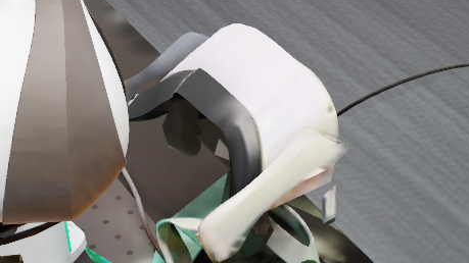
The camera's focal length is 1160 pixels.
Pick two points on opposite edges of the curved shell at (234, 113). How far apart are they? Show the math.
Physical size: about 18.3 cm
Endpoints: (220, 28), (256, 234)
Apparent size = sqrt((256 - 220)^2 + (234 - 28)^2) = 209 px
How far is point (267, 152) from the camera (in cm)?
90.2
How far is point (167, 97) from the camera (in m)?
0.978
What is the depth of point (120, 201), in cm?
111.8
